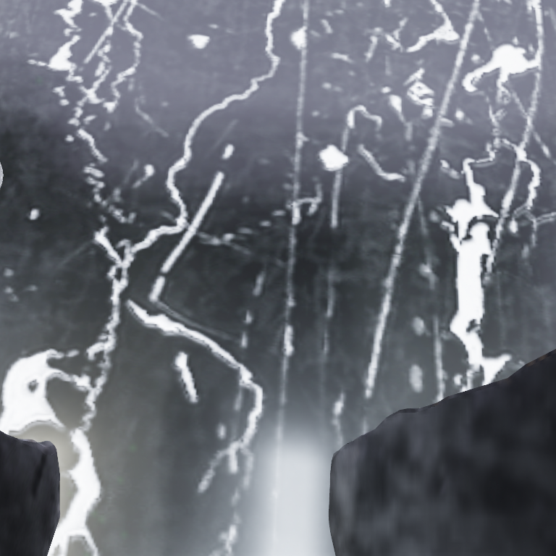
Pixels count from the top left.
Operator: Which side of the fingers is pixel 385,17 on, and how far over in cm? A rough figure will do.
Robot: 5 centimeters right
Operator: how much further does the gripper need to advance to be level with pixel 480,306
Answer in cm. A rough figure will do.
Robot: roughly 6 centimeters
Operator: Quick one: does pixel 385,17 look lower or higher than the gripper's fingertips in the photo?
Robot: higher
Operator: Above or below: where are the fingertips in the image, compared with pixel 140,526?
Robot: above
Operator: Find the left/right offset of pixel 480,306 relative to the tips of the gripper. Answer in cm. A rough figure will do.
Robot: 6 centimeters right
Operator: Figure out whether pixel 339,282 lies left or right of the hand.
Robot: right
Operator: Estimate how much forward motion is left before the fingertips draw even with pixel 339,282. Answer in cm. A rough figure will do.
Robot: roughly 6 centimeters
